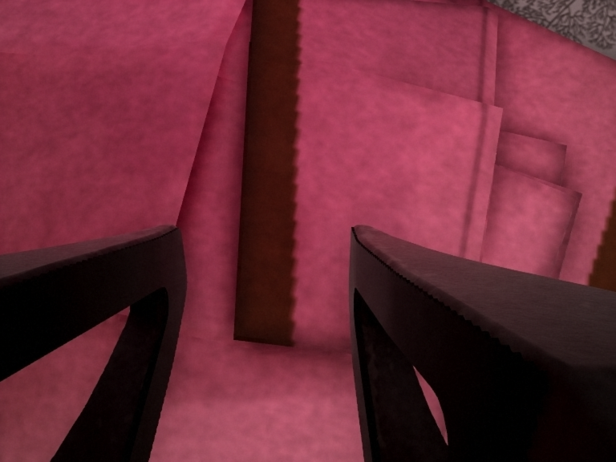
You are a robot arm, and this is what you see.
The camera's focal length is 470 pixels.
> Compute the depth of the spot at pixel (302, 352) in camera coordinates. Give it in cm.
12.6
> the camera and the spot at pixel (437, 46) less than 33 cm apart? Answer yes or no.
yes
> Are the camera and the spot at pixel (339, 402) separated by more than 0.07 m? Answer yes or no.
yes
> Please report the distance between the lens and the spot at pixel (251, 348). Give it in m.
0.126
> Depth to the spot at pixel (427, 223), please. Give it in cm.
13.0
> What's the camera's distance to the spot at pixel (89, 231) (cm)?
12.9
